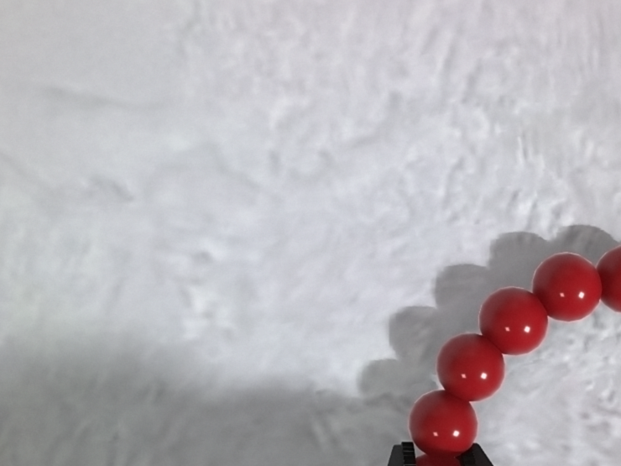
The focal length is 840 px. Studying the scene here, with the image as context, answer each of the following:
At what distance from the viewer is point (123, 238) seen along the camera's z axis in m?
0.13

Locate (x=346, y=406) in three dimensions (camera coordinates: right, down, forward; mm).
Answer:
(5, 26, 127)

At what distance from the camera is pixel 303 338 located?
0.13 metres

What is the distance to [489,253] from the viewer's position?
0.12 metres

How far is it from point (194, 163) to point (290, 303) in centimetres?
2.5

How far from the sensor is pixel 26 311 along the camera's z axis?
12.7 centimetres

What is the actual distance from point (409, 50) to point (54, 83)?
0.05m

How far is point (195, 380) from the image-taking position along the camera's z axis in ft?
0.42

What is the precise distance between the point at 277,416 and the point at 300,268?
0.074 ft

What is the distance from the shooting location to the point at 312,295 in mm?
126

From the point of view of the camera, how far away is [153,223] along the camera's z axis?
12.6cm

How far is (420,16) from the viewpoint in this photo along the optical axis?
12.3 cm

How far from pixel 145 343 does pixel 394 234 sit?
4.1cm

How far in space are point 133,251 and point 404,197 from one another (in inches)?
1.61

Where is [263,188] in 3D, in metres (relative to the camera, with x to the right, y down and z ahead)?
(-0.007, -0.007, 0.125)

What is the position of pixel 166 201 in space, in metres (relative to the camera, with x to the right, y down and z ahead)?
(-0.021, -0.005, 0.126)

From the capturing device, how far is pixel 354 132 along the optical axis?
0.12 metres
